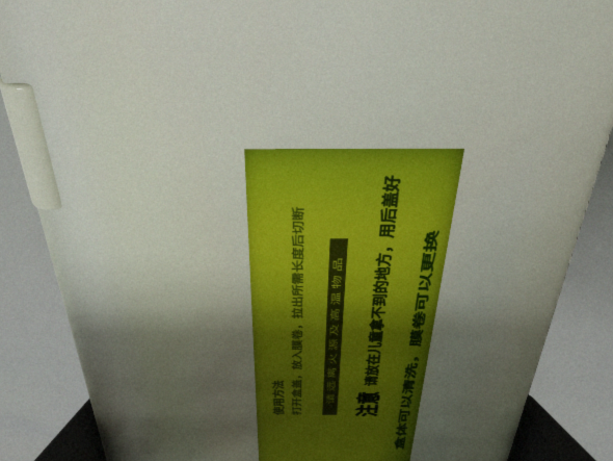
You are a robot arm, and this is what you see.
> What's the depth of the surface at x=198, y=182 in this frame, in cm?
Roughly 8.6 cm from the viewpoint.
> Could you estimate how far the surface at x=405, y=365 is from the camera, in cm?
The depth is 10.6 cm.
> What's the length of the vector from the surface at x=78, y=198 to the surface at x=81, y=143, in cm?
0.8 cm or so.
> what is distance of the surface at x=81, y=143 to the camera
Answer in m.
The depth is 0.082 m.
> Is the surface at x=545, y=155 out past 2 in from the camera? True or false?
true
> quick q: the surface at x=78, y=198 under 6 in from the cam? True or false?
true
